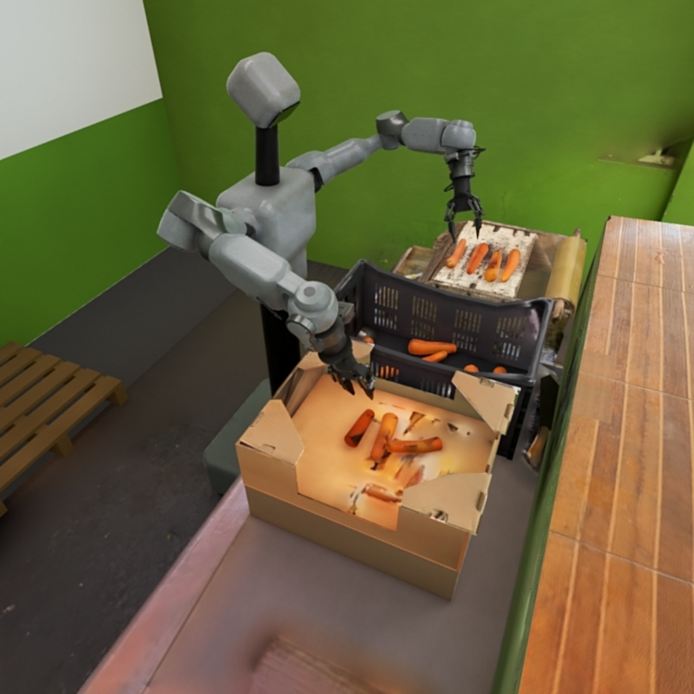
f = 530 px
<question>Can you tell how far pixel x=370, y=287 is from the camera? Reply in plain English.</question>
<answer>The camera is 1.66 m from pixel x=370, y=287.</answer>
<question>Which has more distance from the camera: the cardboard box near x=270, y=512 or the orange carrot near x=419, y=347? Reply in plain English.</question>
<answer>That would be the orange carrot.</answer>
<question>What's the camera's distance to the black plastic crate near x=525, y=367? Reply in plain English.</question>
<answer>1.60 m, roughly.</answer>
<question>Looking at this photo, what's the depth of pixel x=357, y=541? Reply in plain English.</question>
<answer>1.10 m, roughly.</answer>
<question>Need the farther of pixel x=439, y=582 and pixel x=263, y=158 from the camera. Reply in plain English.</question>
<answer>Pixel x=263, y=158 is the more distant one.</answer>
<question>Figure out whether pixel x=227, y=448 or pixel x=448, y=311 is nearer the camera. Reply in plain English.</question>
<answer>Pixel x=448, y=311, I think.</answer>
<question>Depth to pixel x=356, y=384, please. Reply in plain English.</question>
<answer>1.39 m from the camera.</answer>
